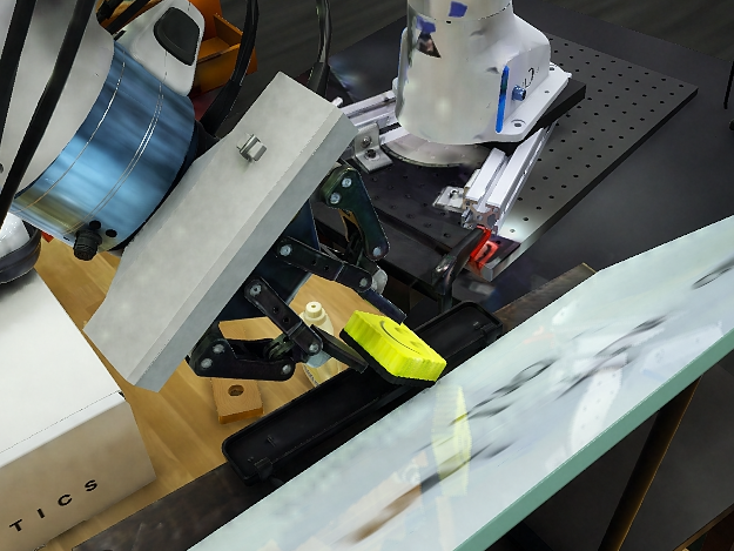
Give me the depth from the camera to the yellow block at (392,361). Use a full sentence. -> The yellow block at (392,361) appears at a camera distance of 51.4cm.
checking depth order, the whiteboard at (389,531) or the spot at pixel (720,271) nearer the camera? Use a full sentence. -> Of the whiteboard at (389,531) and the spot at pixel (720,271), the one in front from the camera's view is the whiteboard at (389,531).
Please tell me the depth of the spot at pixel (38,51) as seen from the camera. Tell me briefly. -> The spot at pixel (38,51) sits 33.8cm from the camera.
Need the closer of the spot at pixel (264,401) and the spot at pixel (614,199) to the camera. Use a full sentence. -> Between the spot at pixel (264,401) and the spot at pixel (614,199), the one that comes first in depth is the spot at pixel (264,401).
